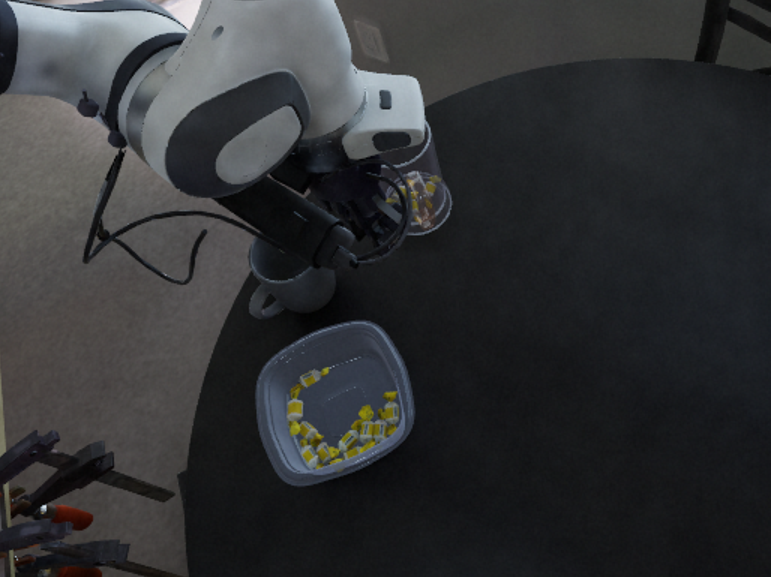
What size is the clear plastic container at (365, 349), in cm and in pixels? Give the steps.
Physical span ≈ 17.8 cm
Edges: (258, 426), (409, 376)
Span in pixels = √((409 − 258)² + (426 − 376)²) = 159 px
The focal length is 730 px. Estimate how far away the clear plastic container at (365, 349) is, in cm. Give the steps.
Distance from the camera = focal length × physical span / span in pixels = 730 × 17.8 / 159 = 81.7 cm
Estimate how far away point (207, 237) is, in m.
1.93
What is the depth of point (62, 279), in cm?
191.7
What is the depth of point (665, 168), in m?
1.00
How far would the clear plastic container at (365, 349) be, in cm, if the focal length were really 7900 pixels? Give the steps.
Distance from the camera = focal length × physical span / span in pixels = 7900 × 17.8 / 159 = 884.4 cm
